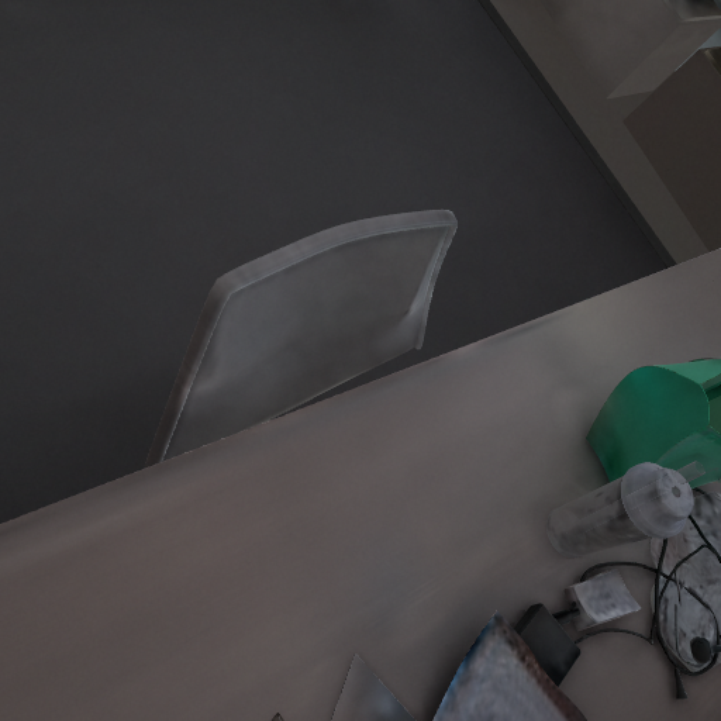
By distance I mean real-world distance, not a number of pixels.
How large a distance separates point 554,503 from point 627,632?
0.640 feet

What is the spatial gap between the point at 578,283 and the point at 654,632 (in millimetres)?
1579

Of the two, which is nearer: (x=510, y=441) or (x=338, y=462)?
(x=338, y=462)

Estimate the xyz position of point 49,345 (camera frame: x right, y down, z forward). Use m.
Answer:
(-0.663, -0.032, 1.683)

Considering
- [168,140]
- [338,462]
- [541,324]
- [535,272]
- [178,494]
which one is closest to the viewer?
[178,494]

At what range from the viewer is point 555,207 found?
265.0 cm

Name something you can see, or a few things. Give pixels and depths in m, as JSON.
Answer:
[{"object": "translucent bottle", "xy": [616, 514], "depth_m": 0.989}, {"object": "grey chair", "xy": [365, 280], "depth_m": 1.074}, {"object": "small white block", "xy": [609, 594], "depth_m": 1.086}]

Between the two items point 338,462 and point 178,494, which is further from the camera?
point 338,462

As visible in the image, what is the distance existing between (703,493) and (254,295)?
808 millimetres

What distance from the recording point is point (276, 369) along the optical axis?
1114 millimetres

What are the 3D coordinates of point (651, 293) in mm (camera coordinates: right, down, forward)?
(533, -123, 1444)

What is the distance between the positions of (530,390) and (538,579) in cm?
28.7

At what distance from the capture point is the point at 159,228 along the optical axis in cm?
192.7

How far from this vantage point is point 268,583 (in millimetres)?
902

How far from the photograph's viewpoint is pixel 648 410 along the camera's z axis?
110.1cm

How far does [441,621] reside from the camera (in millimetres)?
979

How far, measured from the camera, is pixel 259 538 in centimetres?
92.0

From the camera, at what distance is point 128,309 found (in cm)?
180.0
